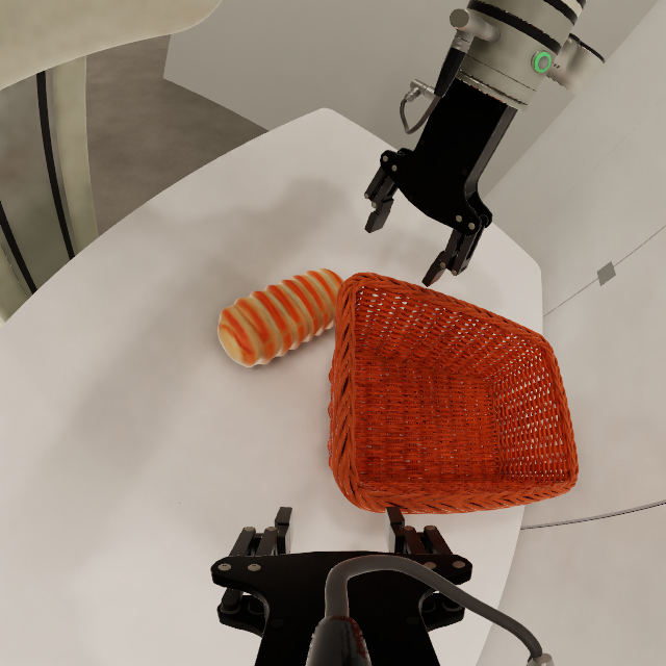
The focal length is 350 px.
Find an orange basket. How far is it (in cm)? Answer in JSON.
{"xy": [352, 472], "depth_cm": 20.3}
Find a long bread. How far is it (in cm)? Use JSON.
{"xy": [301, 304], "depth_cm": 31.3}
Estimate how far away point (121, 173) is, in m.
1.239
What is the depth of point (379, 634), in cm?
6.3
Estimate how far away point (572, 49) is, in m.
0.133
